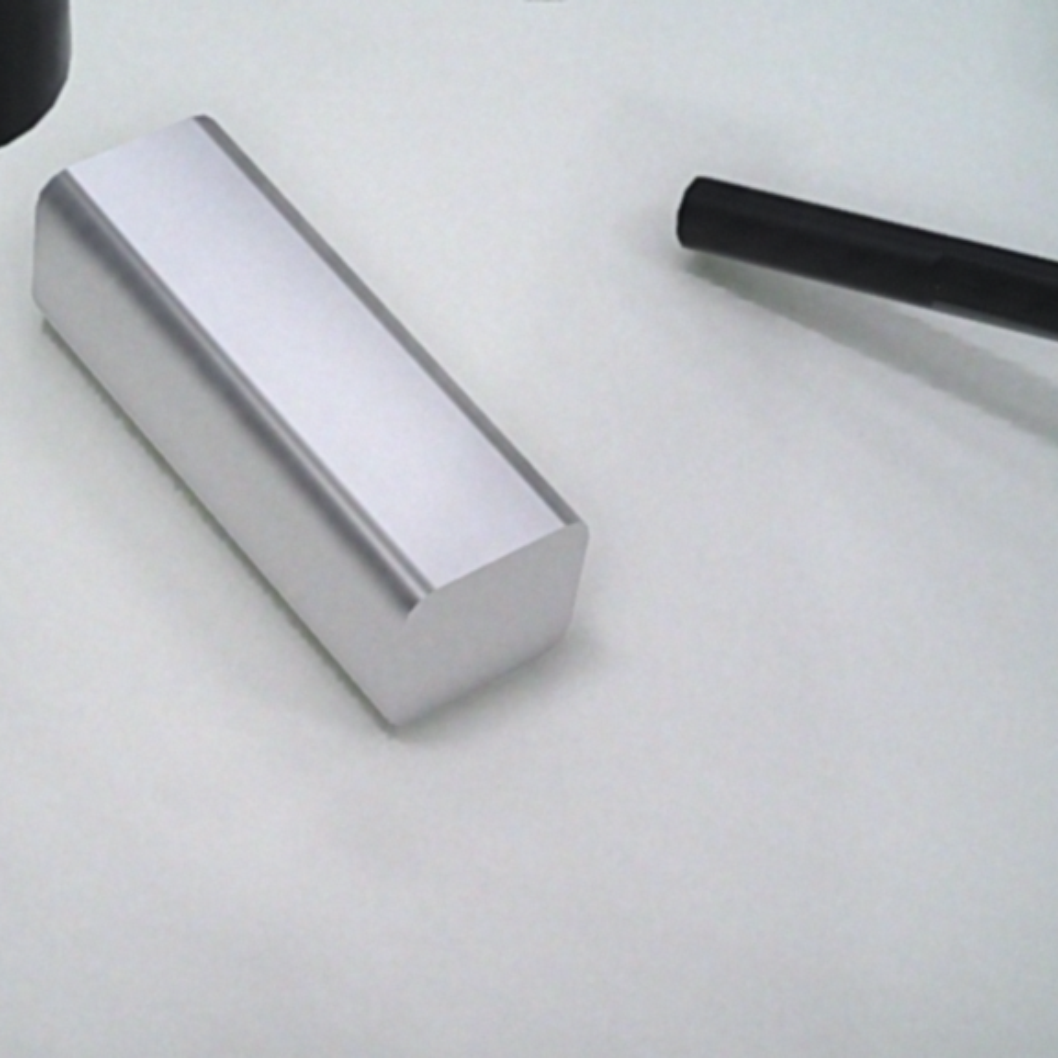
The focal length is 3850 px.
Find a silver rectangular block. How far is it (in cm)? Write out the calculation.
Pixel: (289, 432)
Edges: (92, 157), (524, 666)
Size in pixels = √((524 - 92)² + (666 - 157)²) = 668 px
Actual size ≈ 7.4 cm
Distance from the camera = focal length · actual size / size in pixels = 3850 · 7.4 / 668 = 42.6 cm
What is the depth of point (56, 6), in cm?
23.1
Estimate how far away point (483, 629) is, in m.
0.40
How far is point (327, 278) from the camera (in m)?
0.41
